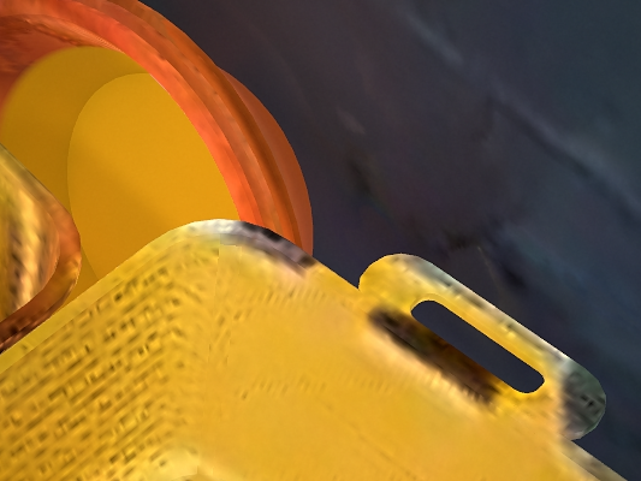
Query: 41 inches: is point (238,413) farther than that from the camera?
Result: No.
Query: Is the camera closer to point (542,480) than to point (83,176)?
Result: Yes.
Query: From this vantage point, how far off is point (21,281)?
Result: I'd estimate 23.1 inches.
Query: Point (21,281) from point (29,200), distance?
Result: My estimate is 1.6 inches.
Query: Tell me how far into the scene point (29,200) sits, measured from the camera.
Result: About 22.0 inches.
